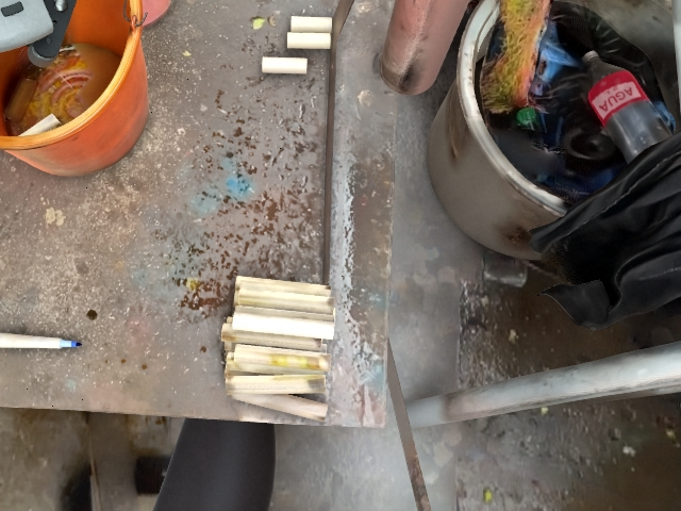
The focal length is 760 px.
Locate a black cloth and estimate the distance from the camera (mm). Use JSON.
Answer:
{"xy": [605, 254], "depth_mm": 1365}

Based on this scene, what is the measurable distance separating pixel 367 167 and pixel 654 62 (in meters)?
0.954

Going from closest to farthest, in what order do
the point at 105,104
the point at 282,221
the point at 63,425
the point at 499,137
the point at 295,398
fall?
1. the point at 105,104
2. the point at 295,398
3. the point at 282,221
4. the point at 499,137
5. the point at 63,425

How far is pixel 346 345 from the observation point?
1.024 meters

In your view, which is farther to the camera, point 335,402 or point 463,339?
point 463,339

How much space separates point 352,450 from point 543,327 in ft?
1.769

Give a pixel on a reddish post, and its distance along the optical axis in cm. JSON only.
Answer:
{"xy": [411, 45], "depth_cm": 98.1}

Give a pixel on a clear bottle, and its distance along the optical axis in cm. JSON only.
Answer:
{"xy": [618, 111], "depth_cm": 150.4}

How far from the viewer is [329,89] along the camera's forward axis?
1098mm

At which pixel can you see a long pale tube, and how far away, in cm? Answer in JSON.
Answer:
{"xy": [309, 329], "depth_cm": 94.3}

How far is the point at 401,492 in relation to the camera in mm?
1726

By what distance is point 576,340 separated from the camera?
1830mm

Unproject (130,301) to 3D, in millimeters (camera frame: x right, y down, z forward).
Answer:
(-283, 62, 1018)

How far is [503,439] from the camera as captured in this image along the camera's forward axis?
1.767 meters

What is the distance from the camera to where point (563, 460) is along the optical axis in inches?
69.50

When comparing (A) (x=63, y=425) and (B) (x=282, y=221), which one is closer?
(B) (x=282, y=221)

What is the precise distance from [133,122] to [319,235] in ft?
0.953

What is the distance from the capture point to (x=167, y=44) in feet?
3.625

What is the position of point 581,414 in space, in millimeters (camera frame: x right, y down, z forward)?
(560, 370, 1791)

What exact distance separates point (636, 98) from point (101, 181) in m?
1.034

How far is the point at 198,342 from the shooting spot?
1012 millimetres
